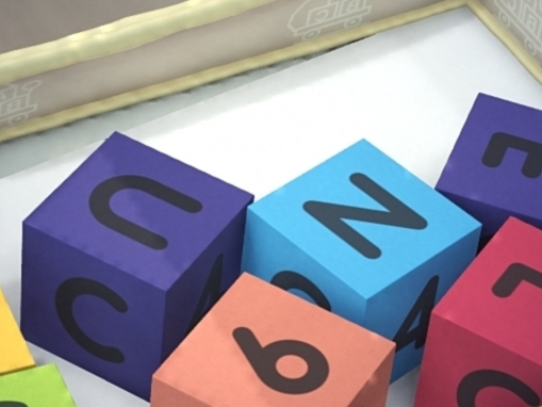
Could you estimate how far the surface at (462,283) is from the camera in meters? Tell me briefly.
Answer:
That's 0.653 m.
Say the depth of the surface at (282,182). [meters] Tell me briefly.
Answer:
Maybe 0.750 m.
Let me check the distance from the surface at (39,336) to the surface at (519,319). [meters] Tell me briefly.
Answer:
Around 0.144 m.
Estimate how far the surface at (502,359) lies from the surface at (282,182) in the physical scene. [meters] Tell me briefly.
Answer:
~0.136 m
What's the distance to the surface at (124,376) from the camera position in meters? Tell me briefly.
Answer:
0.673 m or so.
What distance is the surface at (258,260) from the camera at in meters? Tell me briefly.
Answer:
0.677 m.
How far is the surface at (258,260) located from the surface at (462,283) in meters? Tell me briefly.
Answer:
I'd say 0.064 m.
